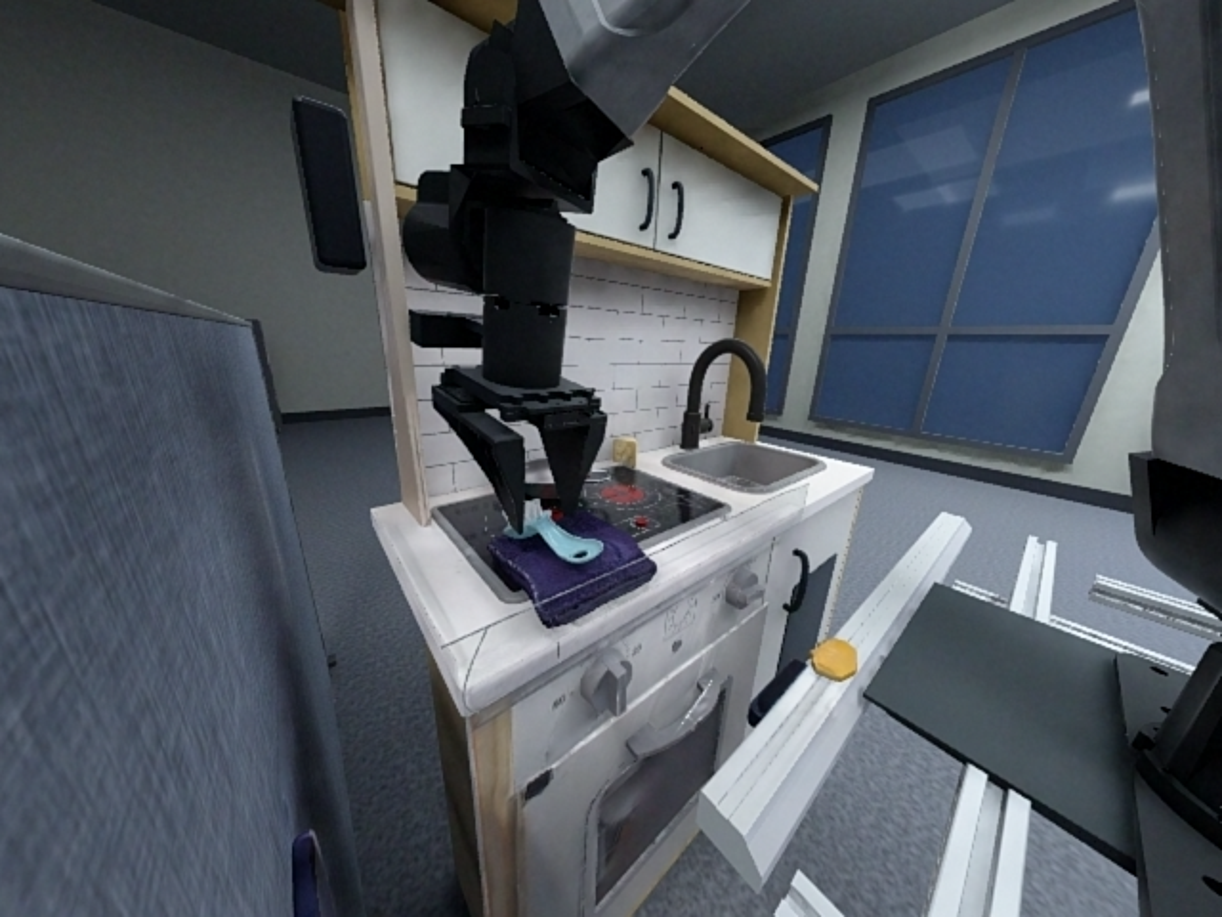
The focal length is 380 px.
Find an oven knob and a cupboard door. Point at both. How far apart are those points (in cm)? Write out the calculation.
Oven knob: pixel (613, 681), depth ≈ 26.3 cm
Cupboard door: pixel (697, 188), depth ≈ 50.4 cm
Gap across the image ≈ 52.7 cm
Depth gap = 50.4 - 26.3 = 24.1 cm
Total distance = √(gap across the image² + depth gap²) = √(52.7² + 24.1²) = 57.9 cm
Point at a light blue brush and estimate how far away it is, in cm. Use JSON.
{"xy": [558, 539], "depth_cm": 29.8}
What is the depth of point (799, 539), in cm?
48.6
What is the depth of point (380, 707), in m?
0.87
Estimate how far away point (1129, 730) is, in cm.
17.6
